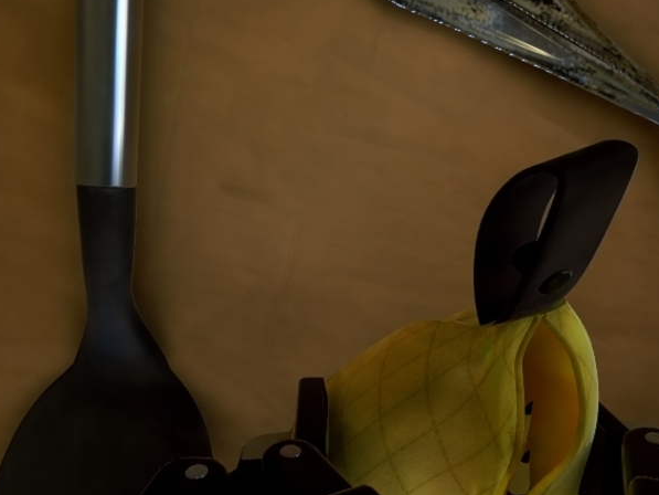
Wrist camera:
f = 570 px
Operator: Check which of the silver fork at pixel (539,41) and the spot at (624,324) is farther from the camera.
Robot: spot at (624,324)
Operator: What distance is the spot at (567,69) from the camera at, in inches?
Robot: 7.9
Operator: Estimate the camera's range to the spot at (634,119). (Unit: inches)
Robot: 8.5
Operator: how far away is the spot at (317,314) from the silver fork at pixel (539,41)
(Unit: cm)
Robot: 12.9
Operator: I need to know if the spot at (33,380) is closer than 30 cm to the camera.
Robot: Yes
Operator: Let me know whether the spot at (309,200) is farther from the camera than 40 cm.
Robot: No
